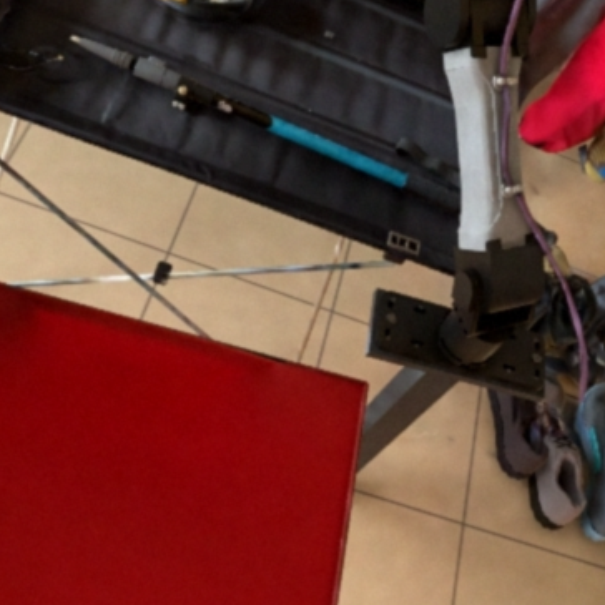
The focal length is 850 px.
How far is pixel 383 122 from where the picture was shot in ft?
3.527

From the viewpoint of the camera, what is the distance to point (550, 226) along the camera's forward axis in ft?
5.772

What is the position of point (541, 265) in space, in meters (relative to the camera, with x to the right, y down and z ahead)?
(0.238, -0.037, 0.822)

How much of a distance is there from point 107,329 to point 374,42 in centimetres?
54.2

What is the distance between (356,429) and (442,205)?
295mm

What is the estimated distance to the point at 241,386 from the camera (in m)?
0.911

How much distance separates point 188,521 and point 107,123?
0.435 meters

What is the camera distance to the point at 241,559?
84.6 cm

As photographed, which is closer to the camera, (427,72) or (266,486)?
(266,486)

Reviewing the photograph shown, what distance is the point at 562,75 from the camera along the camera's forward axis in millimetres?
1382

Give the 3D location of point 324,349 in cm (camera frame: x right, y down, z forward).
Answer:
(4.2, 8.0, 147.7)

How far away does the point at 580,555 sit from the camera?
1430 millimetres

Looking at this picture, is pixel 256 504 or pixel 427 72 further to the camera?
pixel 427 72

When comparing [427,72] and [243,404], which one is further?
[427,72]

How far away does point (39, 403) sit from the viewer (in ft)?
2.828

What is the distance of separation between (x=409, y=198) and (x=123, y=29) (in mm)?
397

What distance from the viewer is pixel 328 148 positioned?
0.998m
